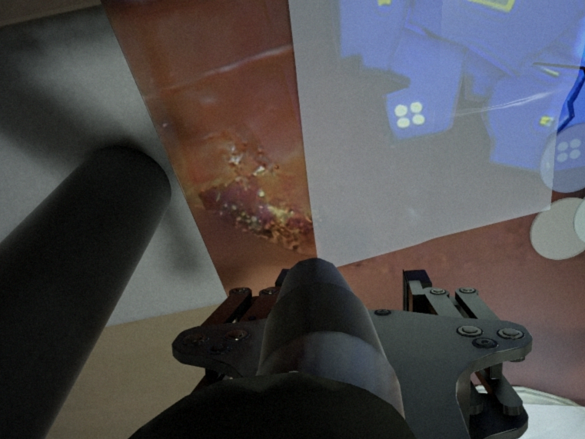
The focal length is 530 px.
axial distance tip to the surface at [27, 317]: 8.3 inches.
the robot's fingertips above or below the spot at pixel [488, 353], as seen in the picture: Above.
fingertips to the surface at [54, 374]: Left: 9.6 inches, then down: 5.6 inches, then forward: 7.8 inches.
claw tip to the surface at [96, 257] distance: 16.7 inches.
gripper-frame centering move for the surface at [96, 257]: Left: 10.3 inches, then down: 3.1 inches.
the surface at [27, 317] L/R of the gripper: Left.
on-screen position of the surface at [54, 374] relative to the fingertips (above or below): Below.
